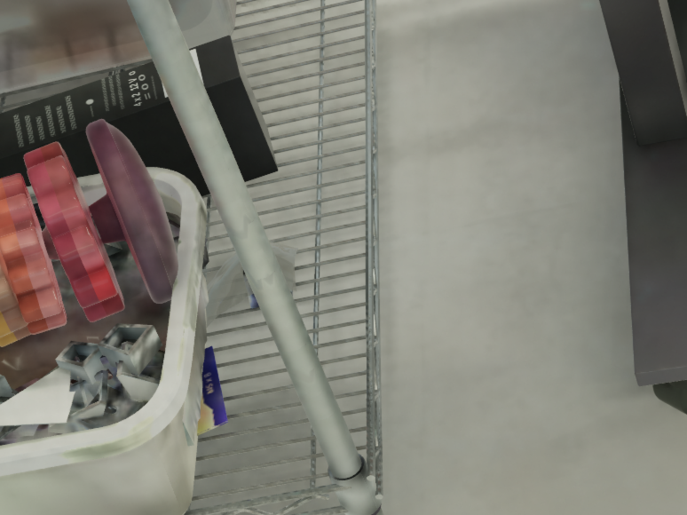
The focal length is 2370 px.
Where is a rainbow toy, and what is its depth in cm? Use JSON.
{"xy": [154, 248], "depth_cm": 181.6}
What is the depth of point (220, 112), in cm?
208.7
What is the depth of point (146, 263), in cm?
182.0
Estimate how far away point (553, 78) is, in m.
2.317
